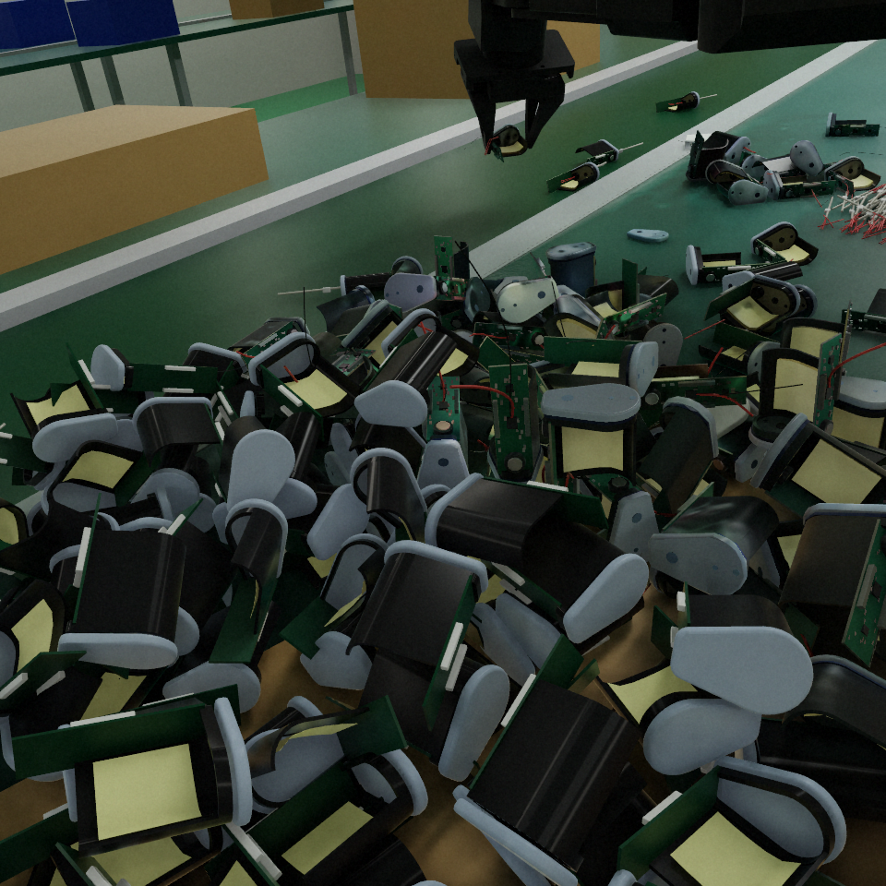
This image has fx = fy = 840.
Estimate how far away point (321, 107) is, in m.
1.51
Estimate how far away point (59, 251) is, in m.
0.86
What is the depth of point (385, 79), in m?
1.51
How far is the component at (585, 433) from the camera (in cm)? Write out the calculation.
Actual span: about 3.6 cm
Edge pixels: (541, 433), (636, 434)
Span in pixels = sqrt((636 - 541)^2 + (434 - 433)^2) = 95 px
Distance from the camera = focal length * actual span / span in pixels = 840 * 3.6 / 95 = 31.8 cm
